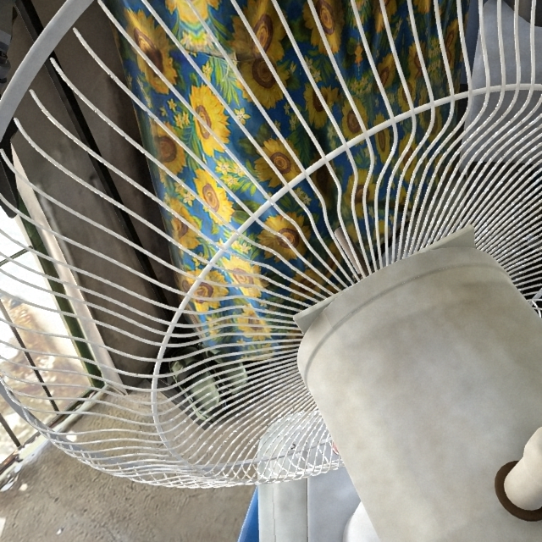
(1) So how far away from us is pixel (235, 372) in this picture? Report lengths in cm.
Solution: It's about 121.0 centimeters away.
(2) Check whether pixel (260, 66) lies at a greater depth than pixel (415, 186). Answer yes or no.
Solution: no
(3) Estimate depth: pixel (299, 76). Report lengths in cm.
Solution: Approximately 87.7 centimeters.
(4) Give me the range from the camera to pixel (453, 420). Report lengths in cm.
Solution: Approximately 16.2 centimeters.
